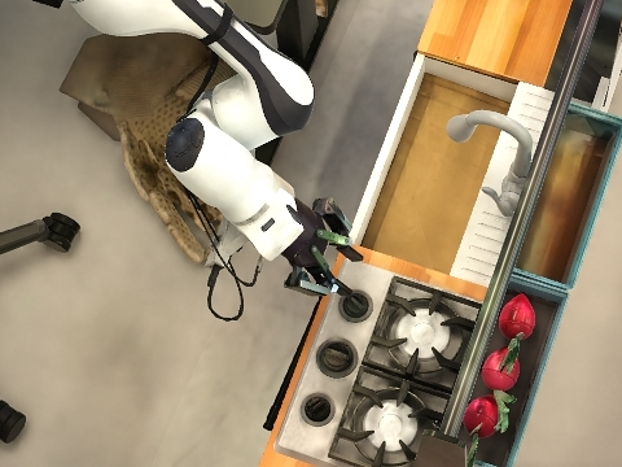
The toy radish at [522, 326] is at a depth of 2.37 metres.
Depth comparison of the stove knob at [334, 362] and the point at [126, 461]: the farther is the point at [126, 461].
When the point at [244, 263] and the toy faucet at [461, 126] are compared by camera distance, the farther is the point at [244, 263].
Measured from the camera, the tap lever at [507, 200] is 2.54 metres away.
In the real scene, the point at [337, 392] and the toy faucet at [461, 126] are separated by 0.41 metres, point to point.
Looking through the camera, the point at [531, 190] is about 2.07 metres away.
